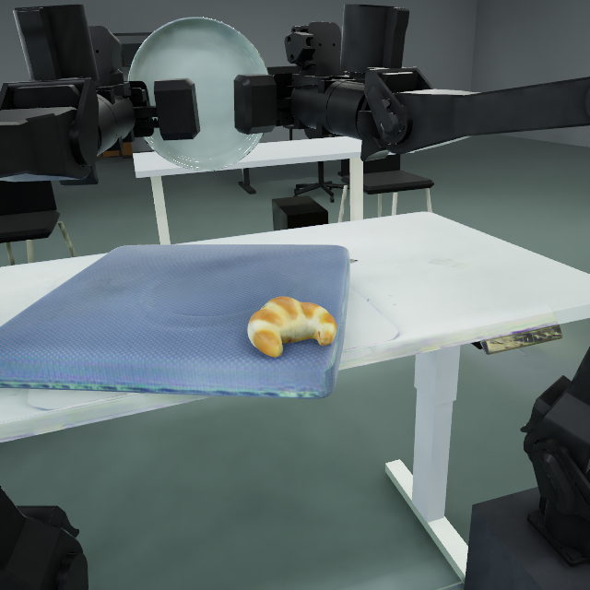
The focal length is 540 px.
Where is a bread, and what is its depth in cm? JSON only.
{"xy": [290, 313], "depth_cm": 59.8}
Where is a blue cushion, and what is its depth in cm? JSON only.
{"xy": [199, 324], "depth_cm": 65.7}
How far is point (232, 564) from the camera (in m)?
1.353
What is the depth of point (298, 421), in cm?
189.7
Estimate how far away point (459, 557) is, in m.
1.300
